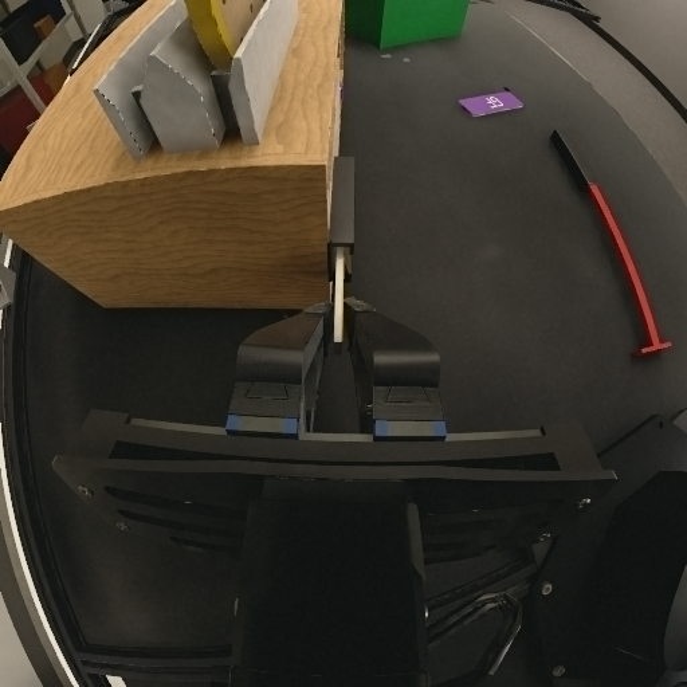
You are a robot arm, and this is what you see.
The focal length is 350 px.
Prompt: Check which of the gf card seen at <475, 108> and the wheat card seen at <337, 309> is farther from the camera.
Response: The gf card.

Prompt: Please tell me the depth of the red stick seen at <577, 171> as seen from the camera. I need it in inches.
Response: 10.1 in.

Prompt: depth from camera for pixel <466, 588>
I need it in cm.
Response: 17.2 cm.

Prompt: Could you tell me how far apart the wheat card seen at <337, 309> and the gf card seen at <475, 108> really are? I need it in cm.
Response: 29.6 cm.

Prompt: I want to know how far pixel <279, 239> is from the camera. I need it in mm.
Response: 145 mm.

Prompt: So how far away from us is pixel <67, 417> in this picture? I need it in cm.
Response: 19.8 cm.

